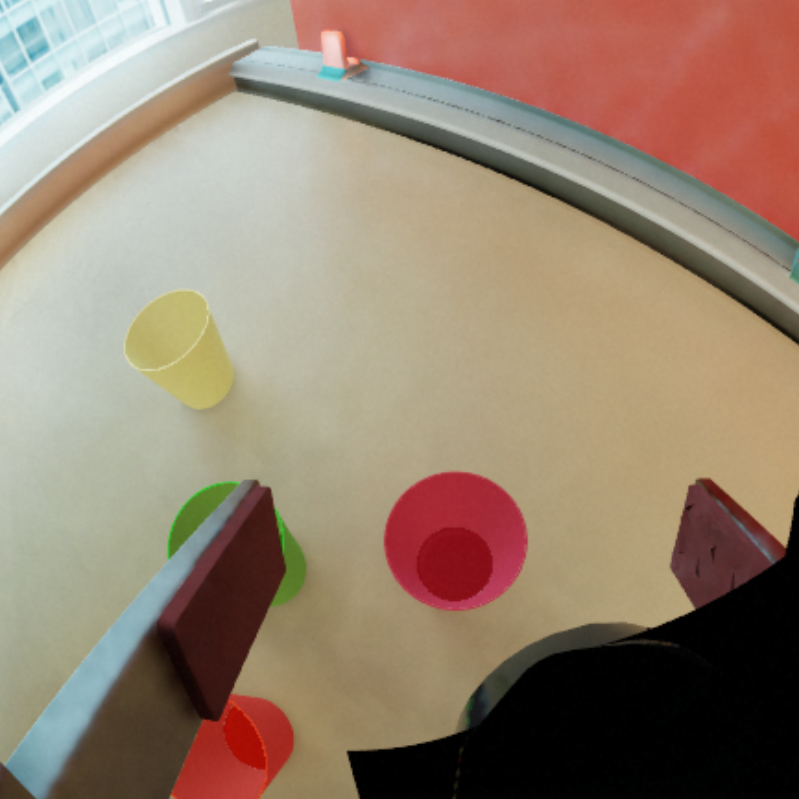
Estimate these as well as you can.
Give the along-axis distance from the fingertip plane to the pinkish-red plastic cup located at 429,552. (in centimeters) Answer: Estimated 19.5 cm.
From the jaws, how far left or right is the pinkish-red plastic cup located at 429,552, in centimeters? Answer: Probably 2.2 cm to the left.
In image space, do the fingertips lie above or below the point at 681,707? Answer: The fingertips appear above the point at 681,707 in the image.
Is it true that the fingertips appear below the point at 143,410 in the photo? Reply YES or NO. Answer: YES.
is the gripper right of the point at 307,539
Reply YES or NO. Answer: YES
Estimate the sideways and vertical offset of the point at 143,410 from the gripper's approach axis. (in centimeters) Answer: You'd move 28.4 cm to the left and 6.0 cm down.
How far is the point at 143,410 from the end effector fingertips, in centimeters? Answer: The gap is 40.2 cm.
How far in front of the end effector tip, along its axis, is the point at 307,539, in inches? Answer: Something like 7.9 in.
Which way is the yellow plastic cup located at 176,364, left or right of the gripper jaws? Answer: The yellow plastic cup located at 176,364? left.
